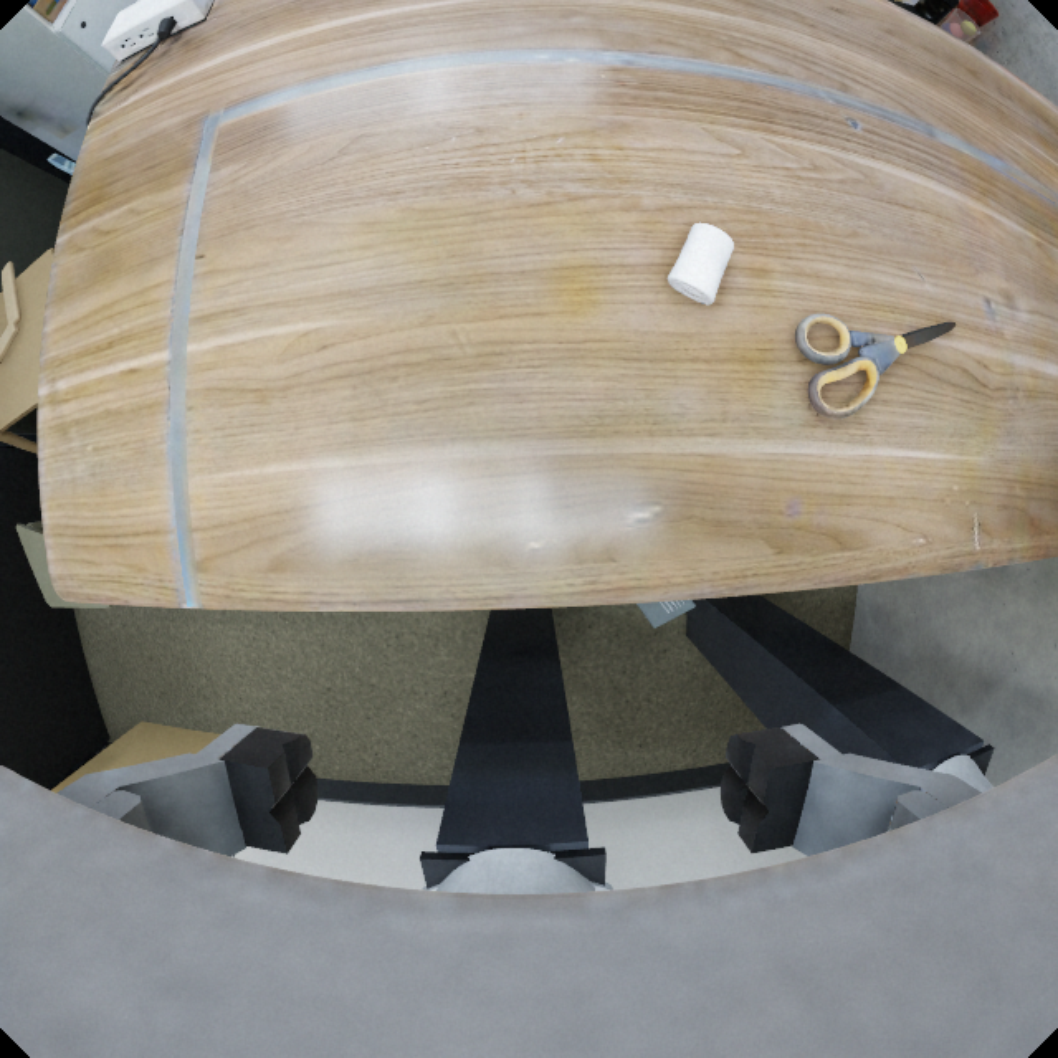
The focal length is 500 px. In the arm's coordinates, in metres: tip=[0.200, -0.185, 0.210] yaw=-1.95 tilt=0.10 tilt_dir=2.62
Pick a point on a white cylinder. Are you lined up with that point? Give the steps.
White cylinder: at (695, 266)
Going straight down, the gripper lands at: (525, 540)
Gap right in the picture ≈ 0.115 m
Gap up in the picture ≈ 0.195 m
Picture right, in the arm's axes = (cos(yaw), sin(yaw)) = (cos(-1.95), sin(-1.95)) = (-0.370, -0.929)
Picture up, in the arm's axes = (-sin(yaw), cos(yaw)) = (0.929, -0.370)
Move = gap right × picture right + gap up × picture up = 0.115 × (-0.370, -0.929) + 0.195 × (0.929, -0.370) = (0.139, -0.179) m
Target = tip + move = (0.200, -0.185) + (0.139, -0.179) = (0.339, -0.364) m
Distance to move = √(0.139² + (-0.179)²) = 0.227 m
Lined up (within 0.02 m)? 0.227 ≥ 0.02, so no
